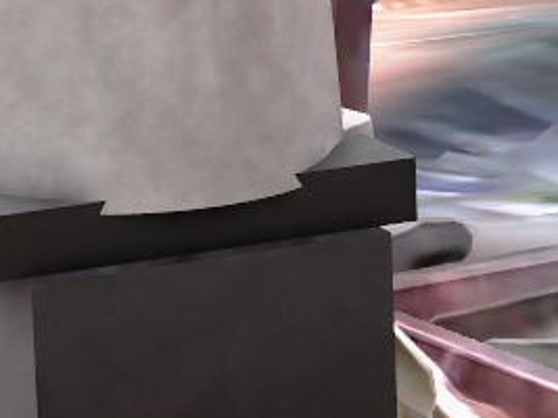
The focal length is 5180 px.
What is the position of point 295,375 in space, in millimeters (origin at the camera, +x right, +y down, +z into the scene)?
(6, 60, 1873)

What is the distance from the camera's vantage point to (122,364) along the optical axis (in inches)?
72.59

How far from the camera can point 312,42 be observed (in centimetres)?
189.2

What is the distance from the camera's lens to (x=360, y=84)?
2277 mm

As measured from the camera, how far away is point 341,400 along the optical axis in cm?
188.3

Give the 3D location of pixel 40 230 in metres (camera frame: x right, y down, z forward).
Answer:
(-0.084, 0.008, 1.831)

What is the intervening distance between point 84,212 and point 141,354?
0.181 feet

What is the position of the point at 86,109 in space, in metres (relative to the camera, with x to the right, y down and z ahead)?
(-0.068, -0.035, 1.840)

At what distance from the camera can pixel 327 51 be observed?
74.99 inches

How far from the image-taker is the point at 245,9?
1852 mm

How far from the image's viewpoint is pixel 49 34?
1841 mm

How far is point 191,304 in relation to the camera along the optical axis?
1.85 metres

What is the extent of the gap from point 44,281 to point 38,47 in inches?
3.32

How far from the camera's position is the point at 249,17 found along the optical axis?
185.4 cm
